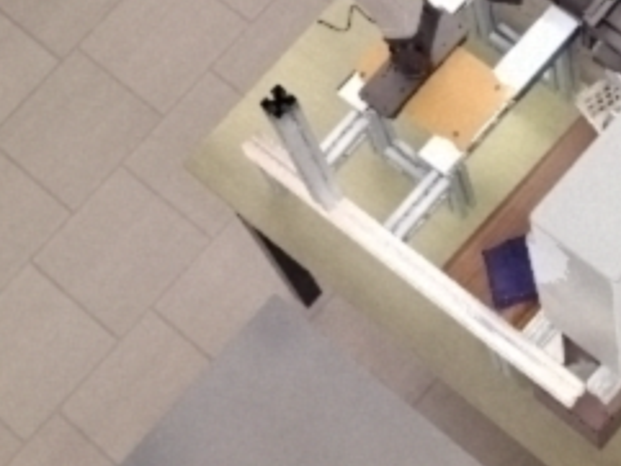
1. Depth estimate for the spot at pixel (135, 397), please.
3.42 meters
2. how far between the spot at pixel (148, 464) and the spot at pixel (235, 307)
0.90 meters
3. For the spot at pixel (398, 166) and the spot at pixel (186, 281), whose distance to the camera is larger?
the spot at pixel (186, 281)
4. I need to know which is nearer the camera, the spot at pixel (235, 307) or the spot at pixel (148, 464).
the spot at pixel (148, 464)
